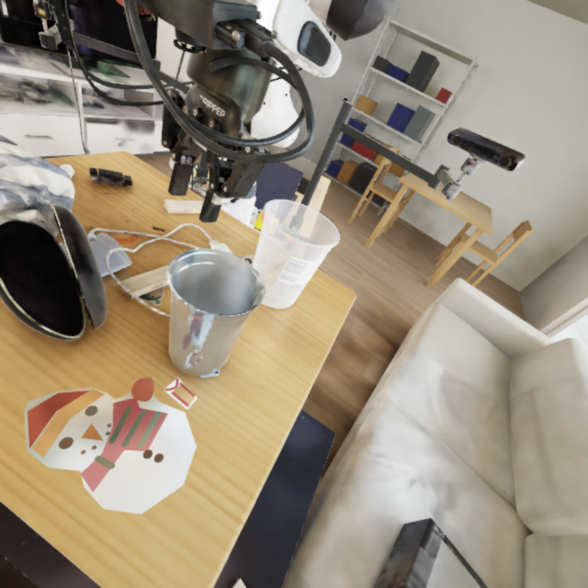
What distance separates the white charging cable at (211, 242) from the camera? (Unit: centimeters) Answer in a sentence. The white charging cable at (211, 242) lies at roughly 49.2 cm from the camera.
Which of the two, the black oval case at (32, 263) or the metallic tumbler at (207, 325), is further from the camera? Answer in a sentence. Of the black oval case at (32, 263) and the metallic tumbler at (207, 325), the one farther from the camera is the black oval case.
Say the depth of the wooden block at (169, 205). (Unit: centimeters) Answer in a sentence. The photo places the wooden block at (169, 205) at a depth of 53.2 cm.
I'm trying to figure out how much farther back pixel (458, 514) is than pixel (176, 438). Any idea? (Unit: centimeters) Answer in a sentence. The depth gap between pixel (176, 438) and the farther pixel (458, 514) is 66.6 cm.
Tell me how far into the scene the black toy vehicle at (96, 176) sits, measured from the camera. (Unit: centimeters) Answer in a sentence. From where the picture was taken, the black toy vehicle at (96, 176) is about 50.9 cm away.
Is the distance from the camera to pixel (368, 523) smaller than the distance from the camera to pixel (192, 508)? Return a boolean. False
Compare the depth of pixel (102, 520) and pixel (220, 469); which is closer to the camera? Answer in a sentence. Between pixel (102, 520) and pixel (220, 469), the one more in the foreground is pixel (102, 520).
